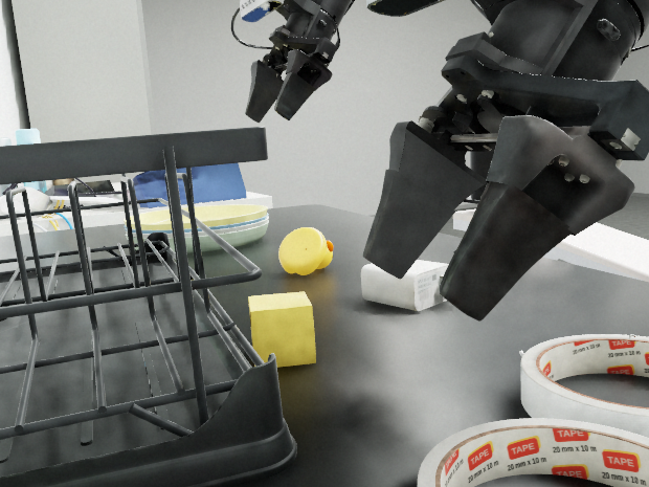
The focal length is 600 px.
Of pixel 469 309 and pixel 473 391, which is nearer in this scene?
pixel 469 309

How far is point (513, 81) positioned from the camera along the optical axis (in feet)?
0.807

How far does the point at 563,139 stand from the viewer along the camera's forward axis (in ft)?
0.702

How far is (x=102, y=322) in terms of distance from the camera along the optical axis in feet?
1.303

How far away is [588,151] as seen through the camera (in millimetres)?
217

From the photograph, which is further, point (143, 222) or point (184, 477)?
point (143, 222)

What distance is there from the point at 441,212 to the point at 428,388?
90 millimetres

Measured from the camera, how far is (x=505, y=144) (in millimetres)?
226

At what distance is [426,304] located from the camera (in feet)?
1.399

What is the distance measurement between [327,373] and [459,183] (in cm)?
12.3

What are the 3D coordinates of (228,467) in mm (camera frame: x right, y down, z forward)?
(-36, 84, 219)

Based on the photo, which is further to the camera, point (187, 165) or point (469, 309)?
point (469, 309)

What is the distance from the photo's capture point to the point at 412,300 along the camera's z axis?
41.8 cm

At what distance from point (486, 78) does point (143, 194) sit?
108.5cm

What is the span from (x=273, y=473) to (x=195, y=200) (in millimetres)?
1108

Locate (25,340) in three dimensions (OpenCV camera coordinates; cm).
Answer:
(-18.8, 6.1, 36.6)

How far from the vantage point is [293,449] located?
0.236 m
